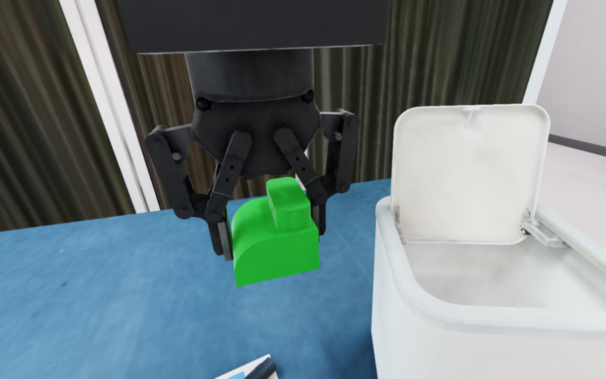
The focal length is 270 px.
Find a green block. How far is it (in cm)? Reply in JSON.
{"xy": [281, 241], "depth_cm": 19.2}
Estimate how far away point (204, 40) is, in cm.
9.1
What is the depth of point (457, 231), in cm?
23.9
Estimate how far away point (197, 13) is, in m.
0.09
